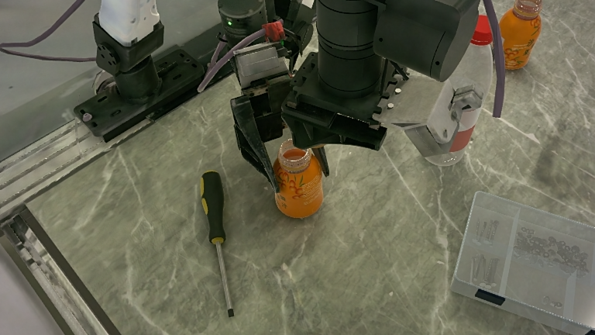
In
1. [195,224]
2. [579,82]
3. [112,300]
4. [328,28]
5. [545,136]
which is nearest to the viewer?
[328,28]

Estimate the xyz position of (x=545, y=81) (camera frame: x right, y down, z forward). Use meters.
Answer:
(0.402, -0.140, 0.825)

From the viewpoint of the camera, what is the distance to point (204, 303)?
614 mm

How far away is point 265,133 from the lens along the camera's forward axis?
2.154ft

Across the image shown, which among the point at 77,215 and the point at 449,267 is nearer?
the point at 449,267

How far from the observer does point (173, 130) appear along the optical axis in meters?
0.779

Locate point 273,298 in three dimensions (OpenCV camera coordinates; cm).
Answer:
(-3.0, 15.8, 61.6)

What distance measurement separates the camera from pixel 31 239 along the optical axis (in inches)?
27.25

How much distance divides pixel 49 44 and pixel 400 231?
697 millimetres

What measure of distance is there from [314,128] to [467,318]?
0.294m

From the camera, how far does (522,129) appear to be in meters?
0.766

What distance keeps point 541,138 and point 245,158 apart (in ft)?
1.447

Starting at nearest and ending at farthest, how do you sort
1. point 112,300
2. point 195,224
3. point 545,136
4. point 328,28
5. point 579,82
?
point 328,28, point 112,300, point 195,224, point 545,136, point 579,82

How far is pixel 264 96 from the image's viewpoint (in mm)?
629

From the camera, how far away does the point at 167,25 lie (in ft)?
3.055

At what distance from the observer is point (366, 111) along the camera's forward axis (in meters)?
0.451

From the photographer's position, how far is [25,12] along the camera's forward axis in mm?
975

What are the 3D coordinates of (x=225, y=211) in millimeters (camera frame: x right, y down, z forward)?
(-97, 59, 691)

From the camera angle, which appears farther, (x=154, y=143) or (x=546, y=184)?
(x=154, y=143)

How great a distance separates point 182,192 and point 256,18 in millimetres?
262

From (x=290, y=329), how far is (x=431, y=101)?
315mm

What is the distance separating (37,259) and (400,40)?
57.0cm

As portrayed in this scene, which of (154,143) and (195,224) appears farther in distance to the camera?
(154,143)
